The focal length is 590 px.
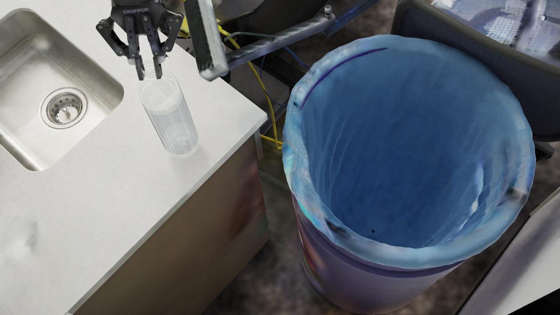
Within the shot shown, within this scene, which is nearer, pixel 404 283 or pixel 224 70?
pixel 224 70

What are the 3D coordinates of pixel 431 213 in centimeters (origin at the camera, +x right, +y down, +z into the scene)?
(44.0, 16.2, 171.1)

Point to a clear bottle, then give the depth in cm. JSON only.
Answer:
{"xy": [156, 102], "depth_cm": 97.5}

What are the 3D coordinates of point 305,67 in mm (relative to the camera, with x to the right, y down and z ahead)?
(98, -352, 2298)

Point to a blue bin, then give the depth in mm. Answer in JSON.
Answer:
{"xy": [432, 187], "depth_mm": 1684}

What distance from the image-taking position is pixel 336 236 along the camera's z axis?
1164mm

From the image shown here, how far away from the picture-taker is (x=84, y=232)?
114.9 cm

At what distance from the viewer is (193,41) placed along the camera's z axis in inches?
41.47

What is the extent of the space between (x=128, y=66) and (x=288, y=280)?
0.97m

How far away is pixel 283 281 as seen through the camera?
1.96 meters

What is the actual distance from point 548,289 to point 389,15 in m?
1.67

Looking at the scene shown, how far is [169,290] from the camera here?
59.39 inches

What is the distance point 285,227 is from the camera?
2.04 metres

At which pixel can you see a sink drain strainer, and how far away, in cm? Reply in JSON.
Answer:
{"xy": [61, 112], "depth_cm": 147.0}

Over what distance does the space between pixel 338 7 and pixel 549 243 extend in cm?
147.3

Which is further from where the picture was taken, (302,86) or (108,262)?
(302,86)

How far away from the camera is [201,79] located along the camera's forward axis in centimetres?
128.1

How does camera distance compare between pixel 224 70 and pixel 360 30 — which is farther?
pixel 360 30

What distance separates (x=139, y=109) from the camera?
1.26 meters

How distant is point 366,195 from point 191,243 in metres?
0.66
